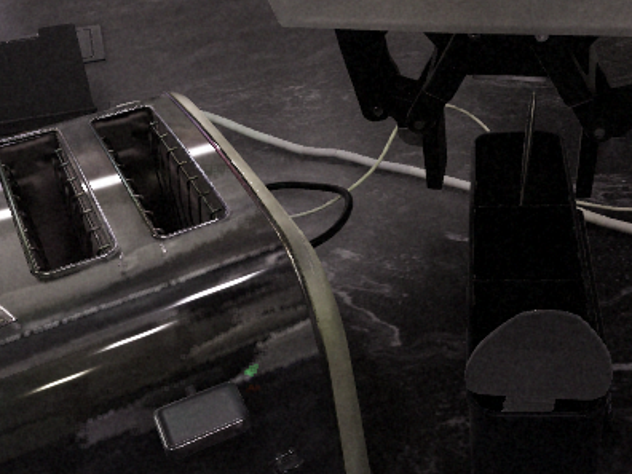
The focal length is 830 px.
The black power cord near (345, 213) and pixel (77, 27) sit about 63.8cm from each other.
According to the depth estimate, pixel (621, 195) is 67.0cm from the camera.
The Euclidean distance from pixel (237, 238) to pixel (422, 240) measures 30.9cm.
